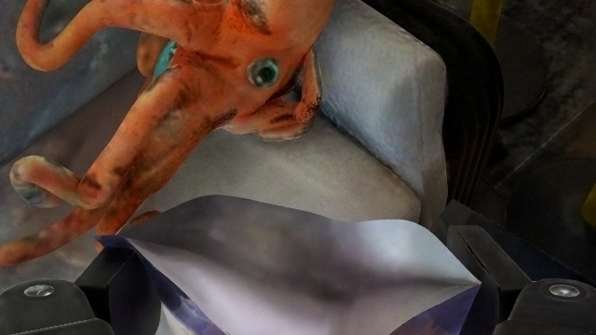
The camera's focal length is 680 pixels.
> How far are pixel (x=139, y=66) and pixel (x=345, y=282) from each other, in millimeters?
~970 millimeters
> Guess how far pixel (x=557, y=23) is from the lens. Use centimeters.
Maybe 173.9 centimeters.
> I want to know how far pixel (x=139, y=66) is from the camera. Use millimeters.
Estimated at 1039 millimeters.
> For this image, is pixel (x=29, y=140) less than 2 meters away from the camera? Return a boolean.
true
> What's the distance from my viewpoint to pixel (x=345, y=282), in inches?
Around 4.7 inches.
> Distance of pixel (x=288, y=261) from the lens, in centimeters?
Estimated at 11.9 centimeters.
